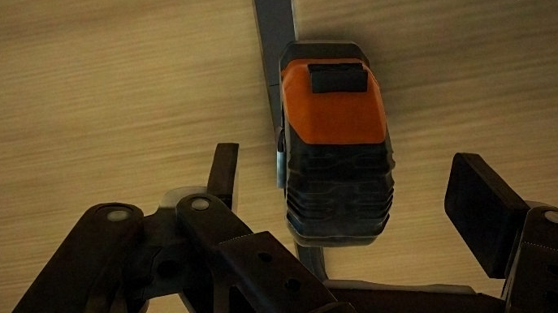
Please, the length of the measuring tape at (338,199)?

~3.2 in

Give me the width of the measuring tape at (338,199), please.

~1.6 in

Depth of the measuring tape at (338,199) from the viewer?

~6.2 in

